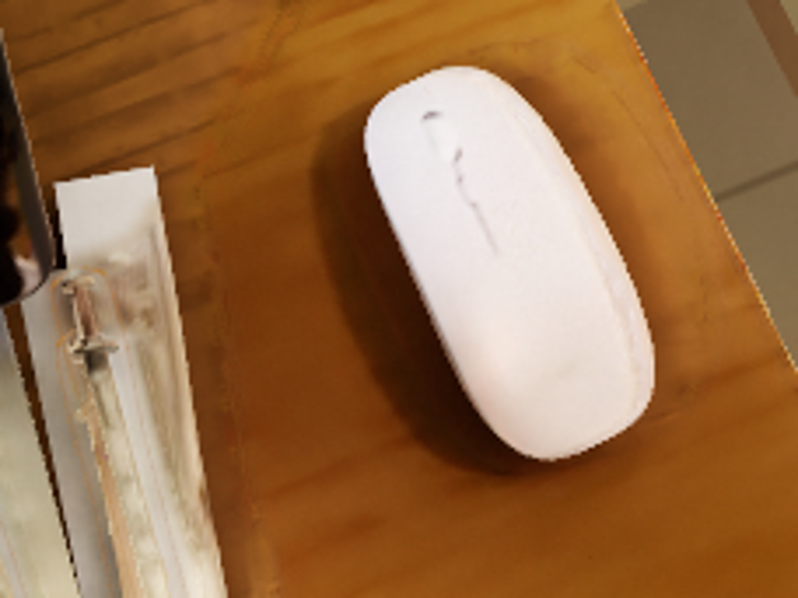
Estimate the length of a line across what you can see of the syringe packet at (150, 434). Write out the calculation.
Physical size ≈ 2.8 cm
Endpoints: (94, 445), (195, 427)
Size in pixels = √((195 − 94)² + (445 − 427)²) = 103 px
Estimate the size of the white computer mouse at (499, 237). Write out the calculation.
Physical size ≈ 11.3 cm
Endpoints: (419, 77), (601, 441)
Size in pixels = √((601 − 419)² + (441 − 77)²) = 407 px
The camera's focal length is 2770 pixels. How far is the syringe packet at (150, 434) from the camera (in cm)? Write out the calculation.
Distance from the camera = focal length × physical size ÷ size in pixels = 2770 × 2.8 ÷ 103 = 75.3 cm
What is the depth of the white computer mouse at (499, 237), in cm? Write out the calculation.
Distance from the camera = focal length × physical size ÷ size in pixels = 2770 × 11.3 ÷ 407 = 76.9 cm
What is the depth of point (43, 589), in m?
0.710
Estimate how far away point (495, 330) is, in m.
0.737
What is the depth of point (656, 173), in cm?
78.3
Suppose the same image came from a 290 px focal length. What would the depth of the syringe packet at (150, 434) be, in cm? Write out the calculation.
Distance from the camera = focal length × physical size ÷ size in pixels = 290 × 2.8 ÷ 103 = 7.9 cm
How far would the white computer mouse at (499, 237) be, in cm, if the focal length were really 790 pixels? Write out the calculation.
Distance from the camera = focal length × physical size ÷ size in pixels = 790 × 11.3 ÷ 407 = 21.9 cm
